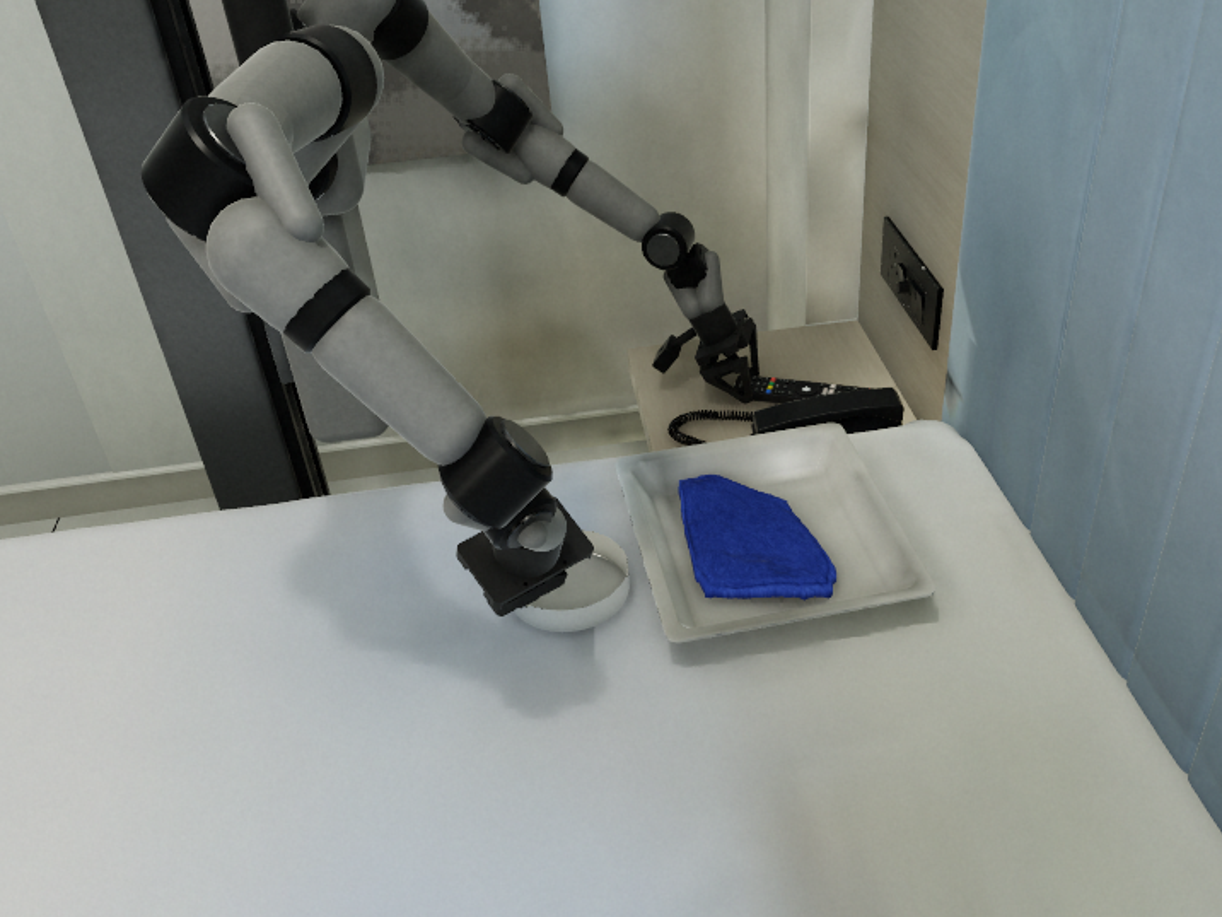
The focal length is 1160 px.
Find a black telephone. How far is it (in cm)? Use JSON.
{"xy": [803, 415], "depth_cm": 153.7}
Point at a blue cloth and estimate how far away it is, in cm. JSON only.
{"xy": [744, 525], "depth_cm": 112.6}
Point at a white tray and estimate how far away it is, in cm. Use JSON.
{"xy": [820, 475], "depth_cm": 120.8}
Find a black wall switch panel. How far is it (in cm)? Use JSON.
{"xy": [895, 239], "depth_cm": 158.6}
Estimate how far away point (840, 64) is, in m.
1.61
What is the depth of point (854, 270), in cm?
180.2
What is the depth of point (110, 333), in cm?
198.5
